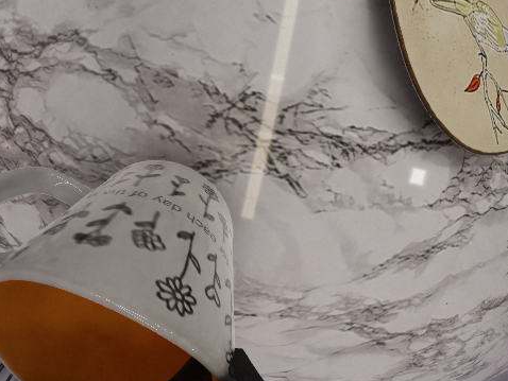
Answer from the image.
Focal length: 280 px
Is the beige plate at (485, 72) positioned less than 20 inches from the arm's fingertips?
Yes
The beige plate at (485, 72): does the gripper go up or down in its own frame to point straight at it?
Up
